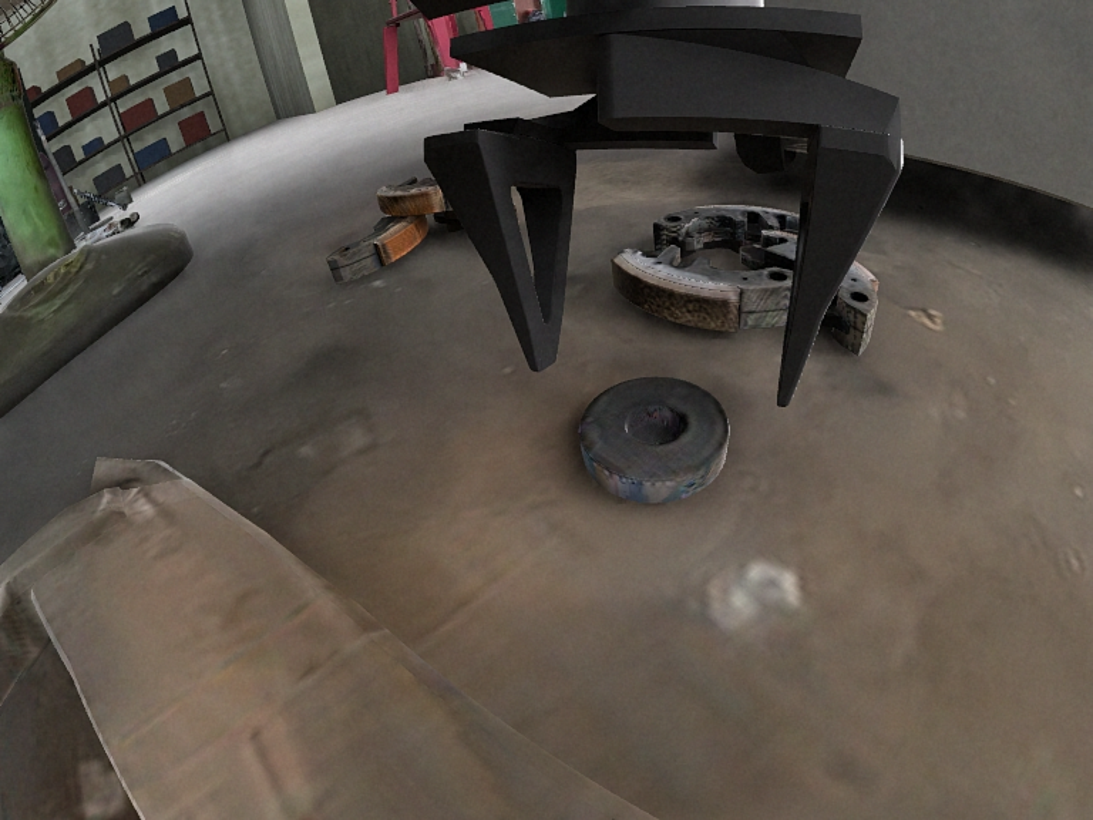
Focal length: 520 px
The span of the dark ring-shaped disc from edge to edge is 4.5 centimeters.
